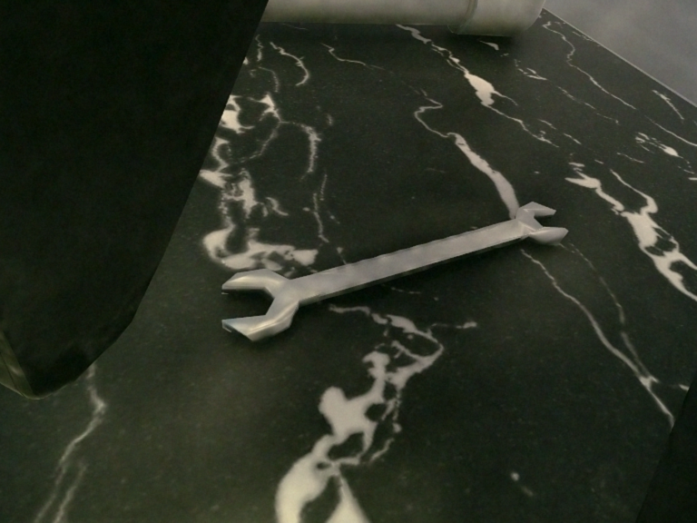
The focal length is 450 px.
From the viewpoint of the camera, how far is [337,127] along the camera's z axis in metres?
0.172

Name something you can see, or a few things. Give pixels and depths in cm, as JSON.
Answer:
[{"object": "spanner", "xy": [351, 280], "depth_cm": 11.8}]

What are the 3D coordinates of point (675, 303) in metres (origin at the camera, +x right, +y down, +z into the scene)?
(0.099, 0.013, 0.135)

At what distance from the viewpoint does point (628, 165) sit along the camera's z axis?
183 millimetres

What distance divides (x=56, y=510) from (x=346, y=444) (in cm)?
5.4

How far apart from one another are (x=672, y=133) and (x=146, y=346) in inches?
9.25

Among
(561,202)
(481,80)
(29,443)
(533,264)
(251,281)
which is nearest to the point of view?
(29,443)

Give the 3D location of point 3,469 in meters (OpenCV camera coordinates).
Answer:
(-0.064, 0.038, 0.083)

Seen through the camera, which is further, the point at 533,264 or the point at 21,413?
the point at 533,264

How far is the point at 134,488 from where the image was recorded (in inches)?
3.29

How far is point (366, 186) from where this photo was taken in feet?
0.496

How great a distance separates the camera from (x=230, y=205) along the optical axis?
5.36 inches

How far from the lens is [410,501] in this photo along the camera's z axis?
0.089m

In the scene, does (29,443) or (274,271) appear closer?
(29,443)

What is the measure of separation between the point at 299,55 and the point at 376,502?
0.187 m

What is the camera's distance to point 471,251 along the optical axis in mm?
132

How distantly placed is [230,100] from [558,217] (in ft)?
0.424

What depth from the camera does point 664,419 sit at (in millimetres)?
109
